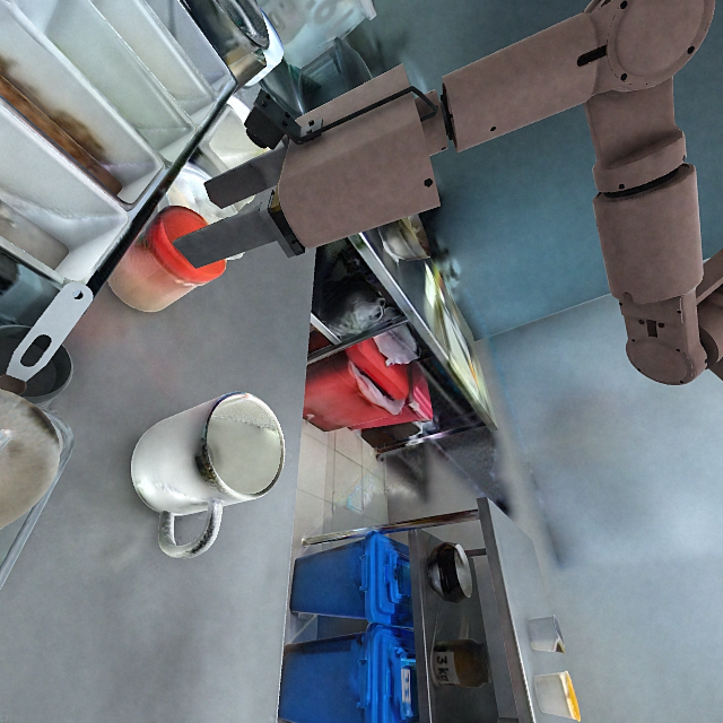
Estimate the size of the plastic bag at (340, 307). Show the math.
Real span ≈ 26.2 cm
Endpoints: (318, 315), (381, 294)
Apparent span = √((381 − 318)² + (315 − 294)²) = 66 px
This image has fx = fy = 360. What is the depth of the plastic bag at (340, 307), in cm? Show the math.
Distance from the camera = focal length × real span ÷ apparent span = 360 × 26.2 ÷ 66 = 142.9 cm
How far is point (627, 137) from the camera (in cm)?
26.9
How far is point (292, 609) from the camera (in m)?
1.442
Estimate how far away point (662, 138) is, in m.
0.266
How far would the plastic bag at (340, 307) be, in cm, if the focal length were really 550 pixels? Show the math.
Distance from the camera = focal length × real span ÷ apparent span = 550 × 26.2 ÷ 66 = 218.3 cm
